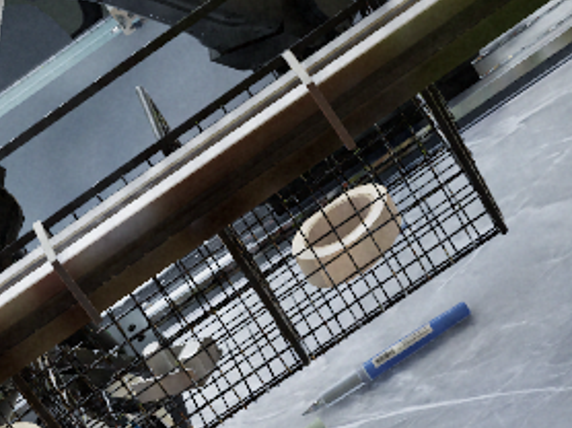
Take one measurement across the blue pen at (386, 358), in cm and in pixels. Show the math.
True size ~ 12.4 cm
Edge pixels: (304, 411), (469, 306)
Apparent size = sqrt((469 - 304)**2 + (411 - 306)**2) = 196 px
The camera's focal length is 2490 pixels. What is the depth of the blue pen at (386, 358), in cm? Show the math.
Distance = focal length * true size / apparent size = 2490 * 12.4 / 196 = 157.5 cm
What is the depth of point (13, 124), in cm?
229.8
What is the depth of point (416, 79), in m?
1.006
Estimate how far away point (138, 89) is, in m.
1.096
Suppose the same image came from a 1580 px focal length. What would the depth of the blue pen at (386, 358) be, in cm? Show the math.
Distance = focal length * true size / apparent size = 1580 * 12.4 / 196 = 100.0 cm
